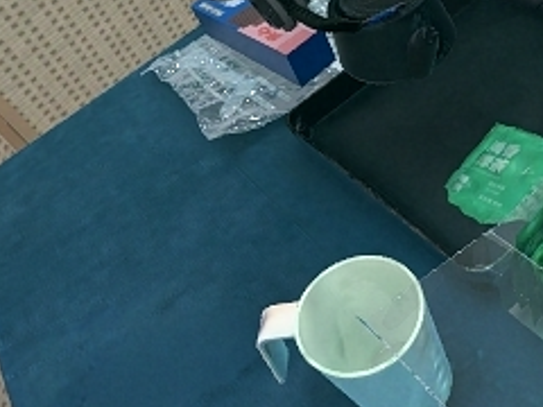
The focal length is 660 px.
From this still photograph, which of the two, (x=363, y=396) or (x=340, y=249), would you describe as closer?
(x=363, y=396)

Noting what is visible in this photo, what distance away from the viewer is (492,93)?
59.1 cm

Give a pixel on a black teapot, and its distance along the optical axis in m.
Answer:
(426, 35), 0.444 m

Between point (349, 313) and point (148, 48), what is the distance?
3.763 feet

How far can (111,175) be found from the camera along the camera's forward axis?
29.52 inches

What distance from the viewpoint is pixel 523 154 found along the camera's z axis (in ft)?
1.69

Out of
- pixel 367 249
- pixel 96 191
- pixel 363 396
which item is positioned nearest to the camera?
pixel 363 396

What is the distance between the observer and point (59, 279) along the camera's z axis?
2.201 ft

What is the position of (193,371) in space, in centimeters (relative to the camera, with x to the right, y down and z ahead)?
(-6.0, 13.1, 53.4)

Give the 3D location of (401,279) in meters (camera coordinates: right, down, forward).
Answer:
(0.080, 0.046, 0.403)

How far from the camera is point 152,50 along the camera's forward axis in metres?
1.47

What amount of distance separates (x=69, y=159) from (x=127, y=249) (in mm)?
203

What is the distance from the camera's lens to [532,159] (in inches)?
20.05

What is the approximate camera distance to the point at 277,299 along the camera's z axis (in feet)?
1.79

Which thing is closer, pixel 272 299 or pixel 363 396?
pixel 363 396

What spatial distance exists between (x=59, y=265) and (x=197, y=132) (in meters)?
0.20

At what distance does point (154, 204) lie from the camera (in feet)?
2.25

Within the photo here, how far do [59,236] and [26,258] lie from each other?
1.58 inches
